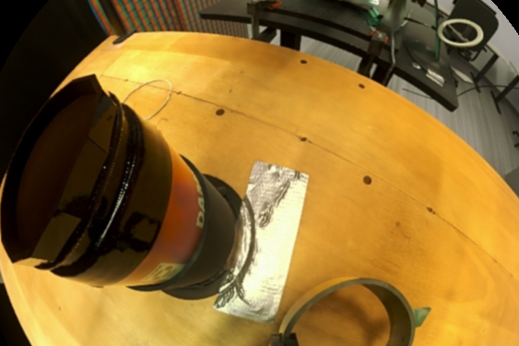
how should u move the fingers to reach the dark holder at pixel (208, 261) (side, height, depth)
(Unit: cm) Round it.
Left by 4 cm, up by 5 cm, forward by 1 cm.

